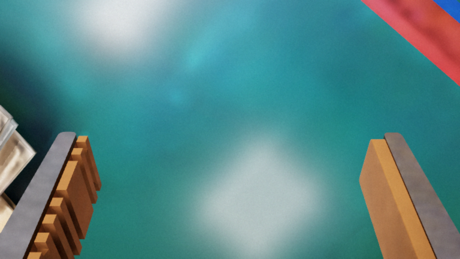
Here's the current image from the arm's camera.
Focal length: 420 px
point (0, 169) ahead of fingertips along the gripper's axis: 7.2 cm.
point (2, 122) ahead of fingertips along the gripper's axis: 7.2 cm.
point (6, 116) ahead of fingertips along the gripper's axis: 7.3 cm.
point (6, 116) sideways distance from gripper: Left by 9.8 cm.
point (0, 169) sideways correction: Left by 11.1 cm.
